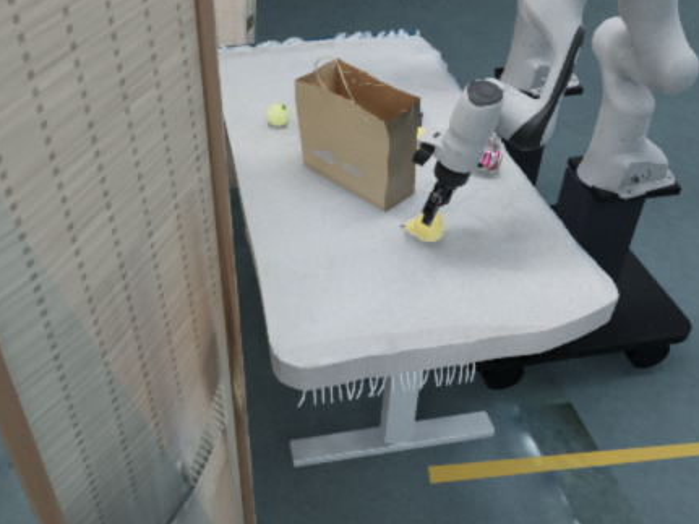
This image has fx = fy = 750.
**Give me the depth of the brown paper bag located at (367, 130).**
Approximately 1.69 m

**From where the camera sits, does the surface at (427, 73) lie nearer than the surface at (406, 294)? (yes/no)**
No

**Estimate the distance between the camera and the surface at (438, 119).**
Approximately 2.15 m

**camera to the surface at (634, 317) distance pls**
Approximately 2.41 m

